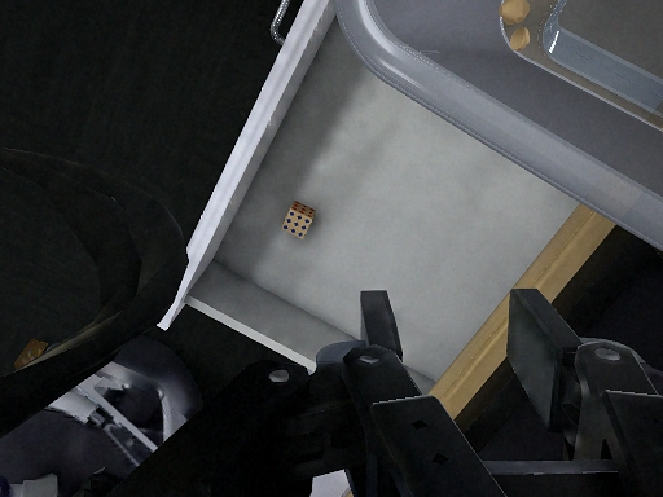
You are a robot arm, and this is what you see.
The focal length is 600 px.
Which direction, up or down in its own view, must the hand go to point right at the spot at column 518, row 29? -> up
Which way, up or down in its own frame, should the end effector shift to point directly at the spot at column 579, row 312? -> down
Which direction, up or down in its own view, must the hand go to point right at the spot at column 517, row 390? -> down
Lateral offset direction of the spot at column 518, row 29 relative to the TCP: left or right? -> right
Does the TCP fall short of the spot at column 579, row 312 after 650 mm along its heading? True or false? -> false
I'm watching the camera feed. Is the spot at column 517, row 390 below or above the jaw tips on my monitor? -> below
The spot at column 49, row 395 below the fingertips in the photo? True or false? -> true
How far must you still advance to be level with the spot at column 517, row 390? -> 324 mm
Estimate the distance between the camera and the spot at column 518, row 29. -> 450 mm
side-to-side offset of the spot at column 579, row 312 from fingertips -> right 174 mm
